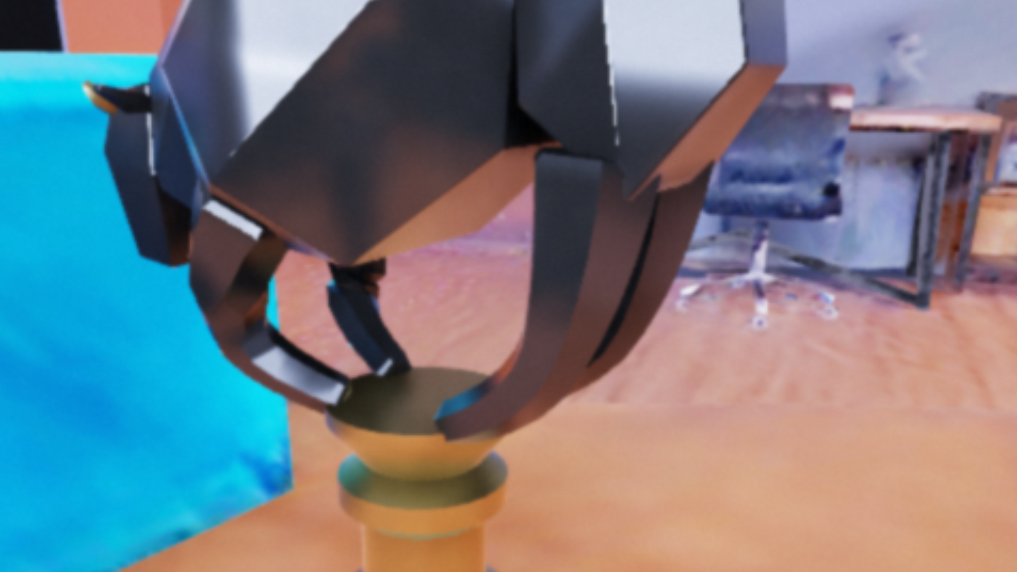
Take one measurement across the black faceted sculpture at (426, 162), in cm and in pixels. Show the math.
Physical size: about 10.5 cm
Endpoints: (160, 49), (677, 270)
Size in the image = sqrt((677 - 160)^2 + (270 - 49)^2) = 562 px
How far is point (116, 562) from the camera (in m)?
0.288
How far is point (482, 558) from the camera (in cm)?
20.7
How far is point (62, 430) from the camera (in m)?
0.265
